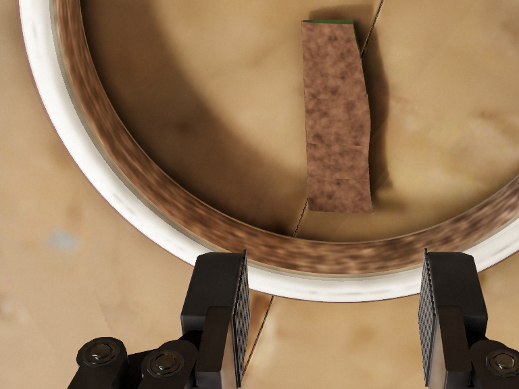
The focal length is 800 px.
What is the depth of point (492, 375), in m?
0.118
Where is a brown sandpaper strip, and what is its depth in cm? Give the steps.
Position in the image: (336, 154)
Endpoints: (334, 19), (341, 212)
Span in the image = √((341 - 334)² + (212 - 19)²) = 193 px
True span ≈ 5.8 cm
Depth = focal length · true span / span in the image = 800 · 5.8 / 193 = 24.0 cm
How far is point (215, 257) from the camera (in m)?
0.141
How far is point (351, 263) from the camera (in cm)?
23.9
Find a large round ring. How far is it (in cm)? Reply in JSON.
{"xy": [292, 263], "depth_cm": 23.6}
